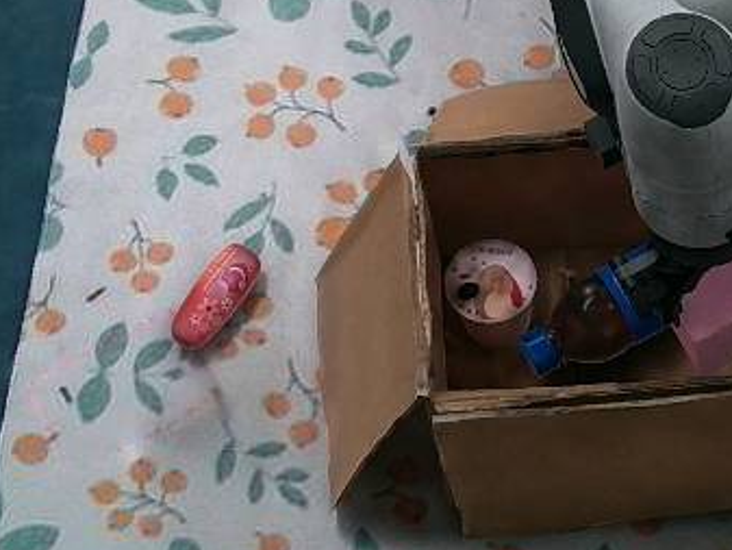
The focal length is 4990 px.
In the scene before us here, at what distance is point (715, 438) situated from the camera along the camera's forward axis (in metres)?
3.314

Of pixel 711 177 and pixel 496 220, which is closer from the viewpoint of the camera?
pixel 711 177

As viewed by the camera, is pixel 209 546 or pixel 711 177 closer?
pixel 711 177

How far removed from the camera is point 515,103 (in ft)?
11.402

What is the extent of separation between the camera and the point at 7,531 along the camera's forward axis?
3.455 m

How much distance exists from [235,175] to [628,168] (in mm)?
493

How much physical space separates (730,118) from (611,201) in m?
0.418

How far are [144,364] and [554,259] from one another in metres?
0.297

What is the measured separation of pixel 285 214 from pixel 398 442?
197 mm

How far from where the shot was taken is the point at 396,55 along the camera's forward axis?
3.584 m

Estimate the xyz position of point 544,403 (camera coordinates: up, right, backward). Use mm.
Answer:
(-84, 117, -3286)

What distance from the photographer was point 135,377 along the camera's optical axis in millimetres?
3496

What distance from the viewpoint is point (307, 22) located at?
360.3 centimetres

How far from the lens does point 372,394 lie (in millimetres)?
3354

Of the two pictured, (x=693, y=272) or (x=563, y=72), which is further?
(x=563, y=72)

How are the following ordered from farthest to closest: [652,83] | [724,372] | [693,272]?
[724,372] > [693,272] > [652,83]

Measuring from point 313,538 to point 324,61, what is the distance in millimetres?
369

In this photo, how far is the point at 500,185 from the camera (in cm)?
340.9

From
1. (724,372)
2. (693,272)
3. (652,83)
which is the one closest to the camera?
(652,83)

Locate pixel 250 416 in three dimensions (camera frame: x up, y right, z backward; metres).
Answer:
(-0.098, -0.080, -3.473)

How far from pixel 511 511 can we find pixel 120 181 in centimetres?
39.7

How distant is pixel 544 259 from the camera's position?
349.5cm

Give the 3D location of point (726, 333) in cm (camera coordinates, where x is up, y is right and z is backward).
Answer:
(-3.9, 23.9, -330.7)
